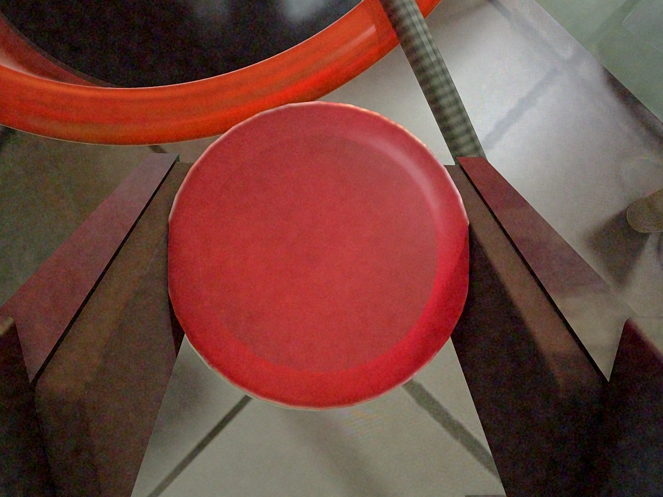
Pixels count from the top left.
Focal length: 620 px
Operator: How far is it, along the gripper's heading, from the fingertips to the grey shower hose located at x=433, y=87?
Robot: around 0.17 m
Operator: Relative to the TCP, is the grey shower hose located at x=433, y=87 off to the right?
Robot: yes
